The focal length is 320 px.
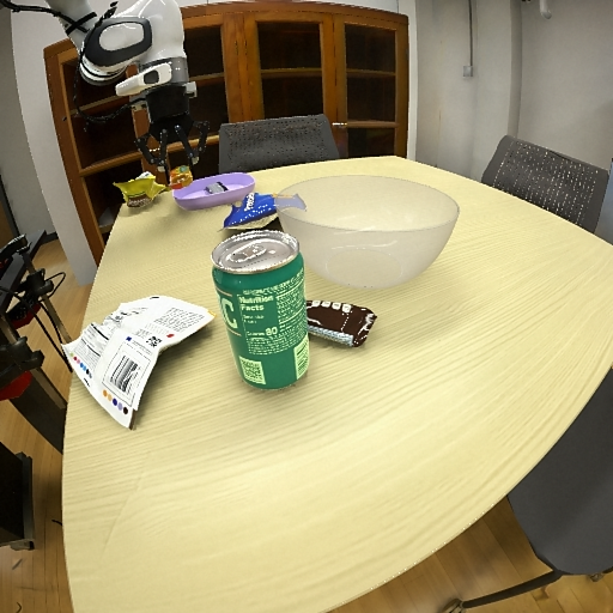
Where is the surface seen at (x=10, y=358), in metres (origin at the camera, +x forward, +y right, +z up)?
(0.296, -0.412, -0.072)

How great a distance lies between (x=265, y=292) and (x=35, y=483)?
1.30m

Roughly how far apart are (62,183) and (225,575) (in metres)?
2.14

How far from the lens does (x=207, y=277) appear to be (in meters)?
0.37

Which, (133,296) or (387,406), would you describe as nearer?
(387,406)

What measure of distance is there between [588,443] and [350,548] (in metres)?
0.61

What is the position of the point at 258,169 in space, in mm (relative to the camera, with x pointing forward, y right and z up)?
(1087, -180, 510)

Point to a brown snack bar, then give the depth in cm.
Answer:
[328,320], 26.0 cm

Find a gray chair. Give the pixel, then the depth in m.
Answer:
(594, 201), 0.572 m

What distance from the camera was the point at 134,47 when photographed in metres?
0.31

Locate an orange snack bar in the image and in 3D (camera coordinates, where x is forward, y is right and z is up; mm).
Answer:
(186, 177), at (483, -206, 221)

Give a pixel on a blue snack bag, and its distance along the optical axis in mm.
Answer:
[265, 208], 430 mm

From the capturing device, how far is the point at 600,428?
16.65 inches

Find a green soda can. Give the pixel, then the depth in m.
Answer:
(267, 350), 0.197 m

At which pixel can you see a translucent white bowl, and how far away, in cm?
(334,218), 41.4 cm

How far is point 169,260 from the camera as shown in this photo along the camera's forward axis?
41.7cm

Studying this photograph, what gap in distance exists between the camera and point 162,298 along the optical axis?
0.947ft

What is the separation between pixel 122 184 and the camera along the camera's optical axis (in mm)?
615

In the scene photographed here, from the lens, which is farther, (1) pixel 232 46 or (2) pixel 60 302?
(2) pixel 60 302

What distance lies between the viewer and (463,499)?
0.488 feet

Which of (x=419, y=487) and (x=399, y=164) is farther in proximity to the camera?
(x=399, y=164)

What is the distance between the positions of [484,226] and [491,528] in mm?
804

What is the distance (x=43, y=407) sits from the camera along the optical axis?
0.42 meters
